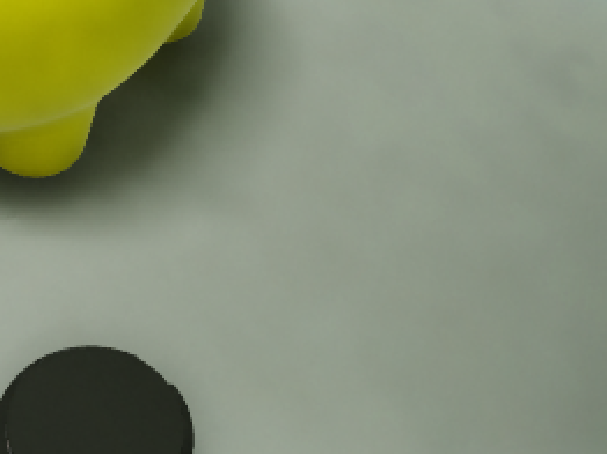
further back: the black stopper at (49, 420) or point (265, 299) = point (265, 299)
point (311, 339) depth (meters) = 0.201
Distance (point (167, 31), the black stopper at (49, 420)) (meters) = 0.072
